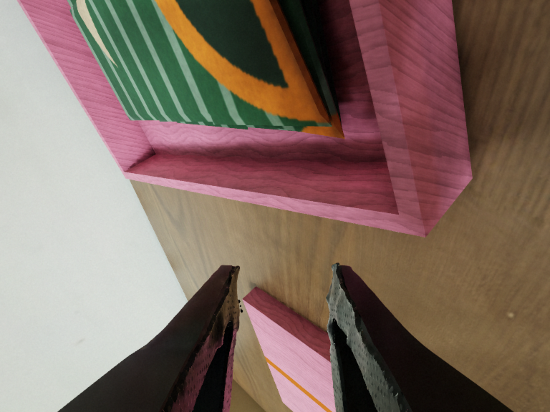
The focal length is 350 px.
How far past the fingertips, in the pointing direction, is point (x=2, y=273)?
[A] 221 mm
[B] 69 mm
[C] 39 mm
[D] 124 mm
A
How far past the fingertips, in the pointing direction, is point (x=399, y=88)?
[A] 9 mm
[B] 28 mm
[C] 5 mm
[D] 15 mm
B
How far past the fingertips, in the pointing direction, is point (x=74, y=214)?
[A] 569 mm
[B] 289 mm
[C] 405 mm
B
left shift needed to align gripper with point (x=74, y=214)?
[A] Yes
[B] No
A
